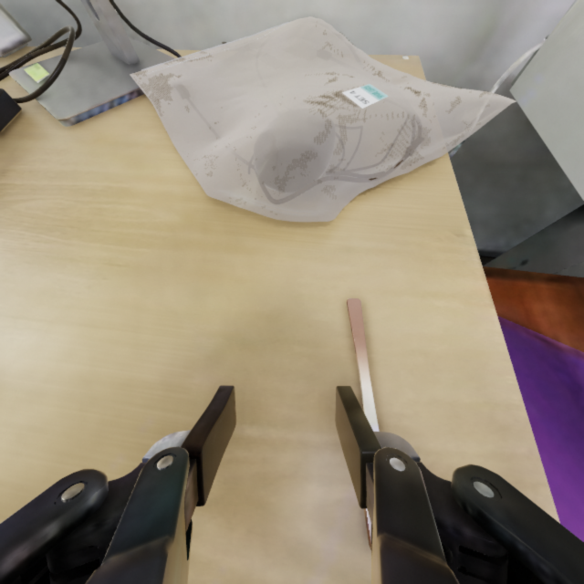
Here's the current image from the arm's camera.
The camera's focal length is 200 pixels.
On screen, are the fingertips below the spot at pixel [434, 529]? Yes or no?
No
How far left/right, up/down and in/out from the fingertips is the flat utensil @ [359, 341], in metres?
Right by 0.055 m, up by 0.015 m and forward by 0.049 m
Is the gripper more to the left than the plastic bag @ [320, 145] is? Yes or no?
Yes
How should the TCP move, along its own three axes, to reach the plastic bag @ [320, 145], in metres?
Right by 0.032 m, up by 0.192 m and forward by 0.109 m
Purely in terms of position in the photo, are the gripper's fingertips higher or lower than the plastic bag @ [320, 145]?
Lower
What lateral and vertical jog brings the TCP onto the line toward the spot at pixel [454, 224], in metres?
Right by 0.168 m and up by 0.117 m
